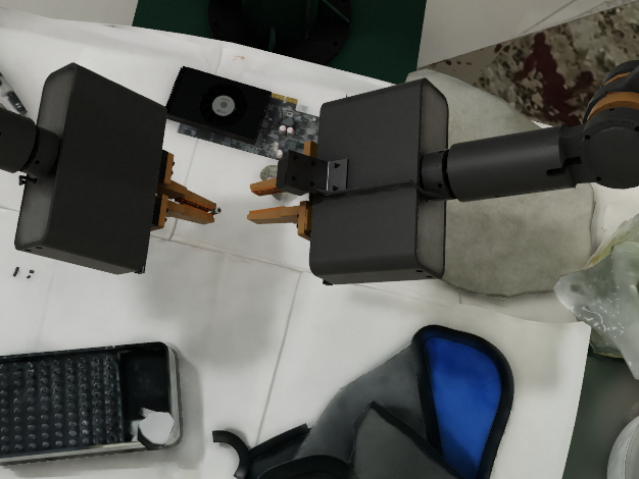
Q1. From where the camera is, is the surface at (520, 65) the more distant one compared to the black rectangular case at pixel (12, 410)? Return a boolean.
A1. True

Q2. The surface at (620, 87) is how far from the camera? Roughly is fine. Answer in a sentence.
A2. The distance from the camera to the surface at (620, 87) is 59 centimeters.

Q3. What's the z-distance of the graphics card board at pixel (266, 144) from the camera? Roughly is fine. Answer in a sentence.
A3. Measured from the camera, the graphics card board at pixel (266, 144) is 89 centimeters away.

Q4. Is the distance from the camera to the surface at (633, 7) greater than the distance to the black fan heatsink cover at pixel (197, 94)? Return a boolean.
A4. True

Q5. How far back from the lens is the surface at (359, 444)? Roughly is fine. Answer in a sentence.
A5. Along the camera's viewing axis, the surface at (359, 444) is 79 centimeters out.

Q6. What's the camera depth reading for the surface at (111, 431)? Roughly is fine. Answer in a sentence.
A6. Along the camera's viewing axis, the surface at (111, 431) is 77 centimeters out.

